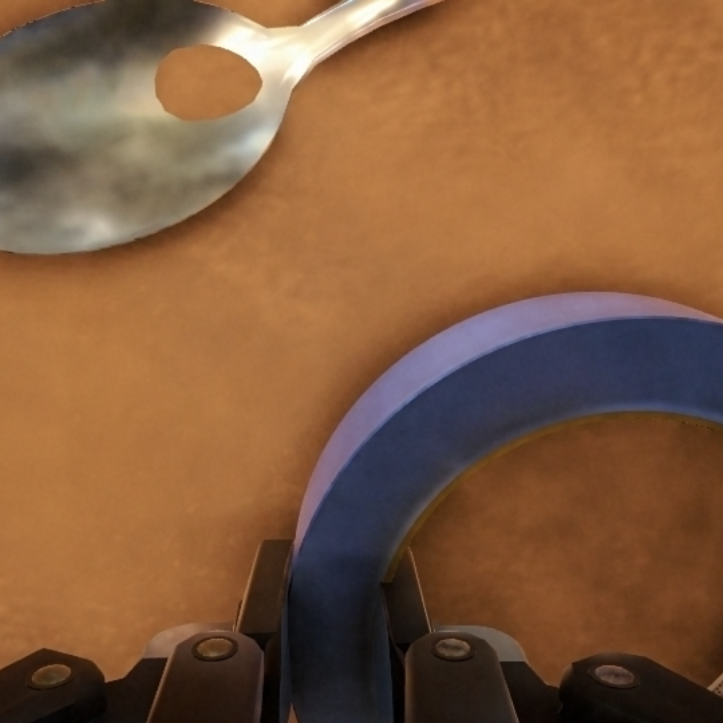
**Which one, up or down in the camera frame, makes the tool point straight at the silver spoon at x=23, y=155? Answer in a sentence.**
In the wrist camera image, pointing straight at the silver spoon requires the gripper to move up.

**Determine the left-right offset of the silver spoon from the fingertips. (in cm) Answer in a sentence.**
I need to move sideways to line up with the silver spoon, and the move is 5.4 cm left.

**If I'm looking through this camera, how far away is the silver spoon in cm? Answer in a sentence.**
In camera coordinates, the silver spoon has a depth of 13.5 cm.

